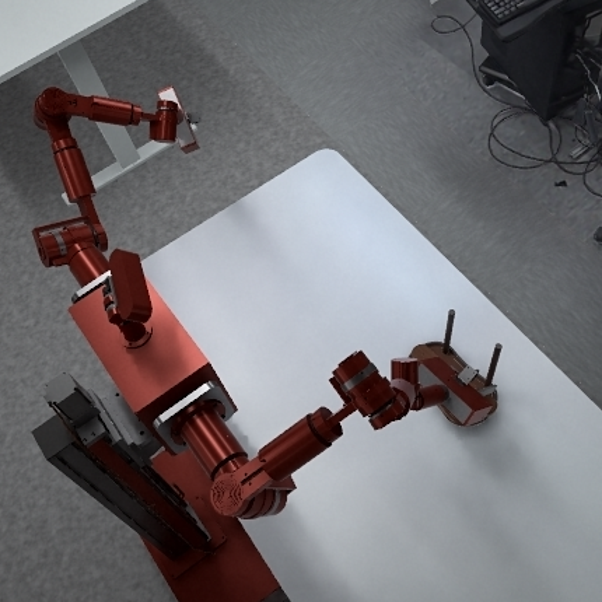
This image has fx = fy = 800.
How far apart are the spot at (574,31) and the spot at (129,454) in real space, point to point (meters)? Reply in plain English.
Around 2.18 m.
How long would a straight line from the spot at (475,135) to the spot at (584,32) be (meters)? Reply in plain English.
Roughly 0.59 m.
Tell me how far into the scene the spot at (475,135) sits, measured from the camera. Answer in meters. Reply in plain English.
Its depth is about 3.30 m.
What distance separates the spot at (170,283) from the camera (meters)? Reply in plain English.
Estimated at 2.20 m.
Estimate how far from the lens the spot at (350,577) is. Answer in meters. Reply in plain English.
That's 1.70 m.
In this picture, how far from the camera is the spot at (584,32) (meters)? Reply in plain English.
2.88 m or so.
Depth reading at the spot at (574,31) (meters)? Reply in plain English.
Maybe 2.86 m.
